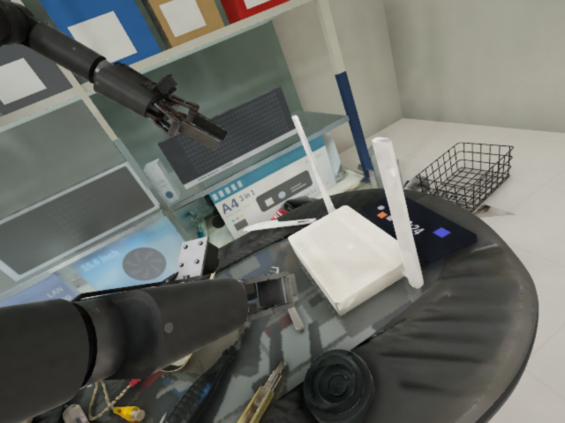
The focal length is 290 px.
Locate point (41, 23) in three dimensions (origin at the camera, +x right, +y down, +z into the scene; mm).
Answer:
(-365, -286, 460)

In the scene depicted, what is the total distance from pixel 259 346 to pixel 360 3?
1726mm

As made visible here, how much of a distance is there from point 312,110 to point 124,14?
3.164ft

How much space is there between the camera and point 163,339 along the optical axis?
0.143 metres

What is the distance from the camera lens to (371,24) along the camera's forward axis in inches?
60.07

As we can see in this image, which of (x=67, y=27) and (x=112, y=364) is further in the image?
(x=67, y=27)

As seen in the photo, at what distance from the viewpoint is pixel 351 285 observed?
0.304m

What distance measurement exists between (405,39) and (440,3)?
0.849ft

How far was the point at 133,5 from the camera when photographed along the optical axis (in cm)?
79.8

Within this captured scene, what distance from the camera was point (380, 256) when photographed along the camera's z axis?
32.3 cm

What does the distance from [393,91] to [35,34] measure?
1706 millimetres

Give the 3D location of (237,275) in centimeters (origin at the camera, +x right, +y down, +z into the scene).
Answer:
(-6.9, 9.9, 44.9)

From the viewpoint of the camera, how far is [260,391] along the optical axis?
0.890 feet

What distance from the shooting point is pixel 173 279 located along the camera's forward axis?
0.230m

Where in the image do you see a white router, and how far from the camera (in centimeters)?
(350, 241), 36.3 centimeters

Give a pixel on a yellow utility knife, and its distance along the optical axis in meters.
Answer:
[260,397], 0.268 meters

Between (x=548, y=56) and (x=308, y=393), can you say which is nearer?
(x=308, y=393)

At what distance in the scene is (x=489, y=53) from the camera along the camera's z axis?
3.843 feet

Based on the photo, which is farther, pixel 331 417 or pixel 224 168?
pixel 224 168
